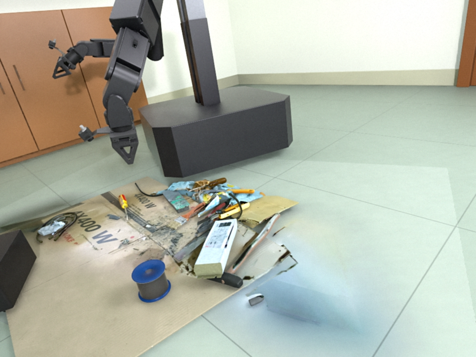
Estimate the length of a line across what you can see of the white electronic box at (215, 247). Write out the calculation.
Physical size ≈ 6.9 cm
Opposite edges: (203, 244), (229, 252)
Apparent size = √((229 - 203)² + (252 - 244)²) = 27 px
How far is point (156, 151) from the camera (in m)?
1.277
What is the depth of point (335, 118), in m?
1.825
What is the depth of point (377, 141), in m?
1.421
